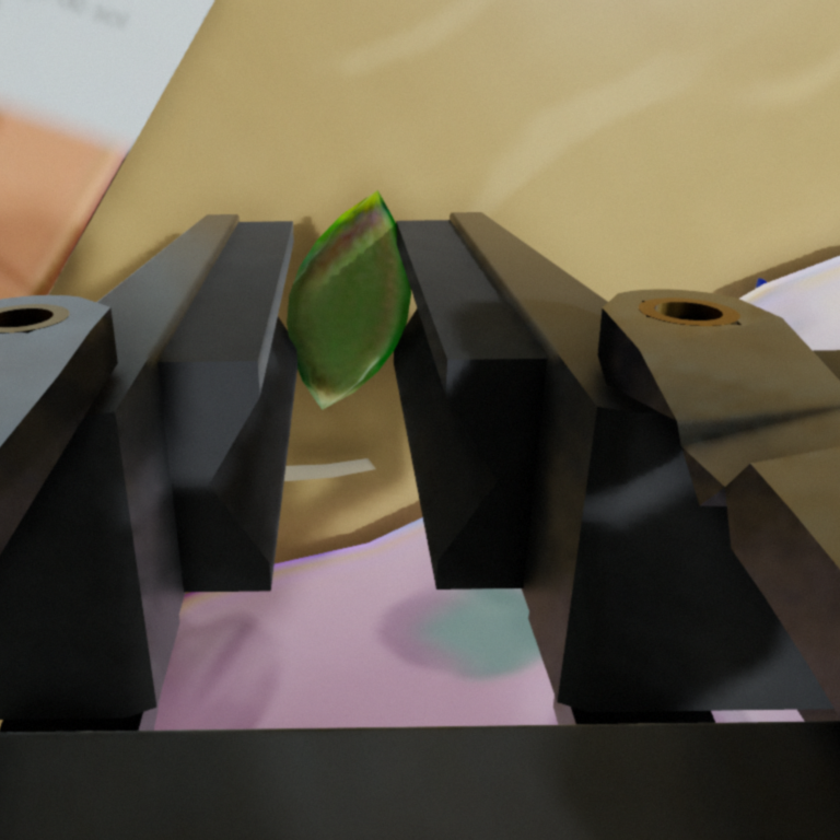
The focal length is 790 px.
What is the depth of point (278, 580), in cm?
15.8
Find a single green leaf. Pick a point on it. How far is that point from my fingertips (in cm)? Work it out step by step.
Where the fingertips would meet: pixel (345, 298), depth: about 11.2 cm
Single green leaf: pixel (364, 279), depth: about 11.0 cm
Forward = object depth - fingertip depth = 11.0 - 11.2 = -0.2 cm
Right of the fingertips: about 0.3 cm
Down from the fingertips: about -0.2 cm
Total distance = sqrt(forward^2 + right^2 + down^2) = sqrt((-0.2)^2 + 0.3^2 + (-0.2)^2) = 0.4 cm
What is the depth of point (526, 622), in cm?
16.3
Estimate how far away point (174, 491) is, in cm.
6.4
